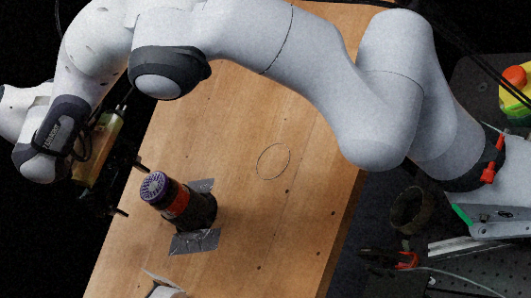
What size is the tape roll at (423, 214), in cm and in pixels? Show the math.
True size ≈ 8.2 cm
Edge pixels: (399, 230), (424, 189)
Apparent size = √((424 − 399)² + (230 − 189)²) = 48 px
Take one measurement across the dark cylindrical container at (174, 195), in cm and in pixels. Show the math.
True size ≈ 7.0 cm
Edge pixels: (161, 214), (182, 184)
Apparent size = √((182 − 161)² + (214 − 184)²) = 37 px
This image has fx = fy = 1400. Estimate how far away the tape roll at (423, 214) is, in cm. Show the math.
Depth = focal length × true size / apparent size = 1400 × 8.2 / 48 = 239.2 cm
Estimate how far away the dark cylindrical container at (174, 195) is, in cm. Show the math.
Depth = focal length × true size / apparent size = 1400 × 7.0 / 37 = 264.9 cm
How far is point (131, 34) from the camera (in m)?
2.074
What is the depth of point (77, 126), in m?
2.228
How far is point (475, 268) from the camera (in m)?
2.301
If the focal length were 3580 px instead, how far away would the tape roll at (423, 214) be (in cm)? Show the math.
Depth = focal length × true size / apparent size = 3580 × 8.2 / 48 = 611.6 cm
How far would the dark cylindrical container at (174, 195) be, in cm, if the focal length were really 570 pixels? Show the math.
Depth = focal length × true size / apparent size = 570 × 7.0 / 37 = 107.8 cm
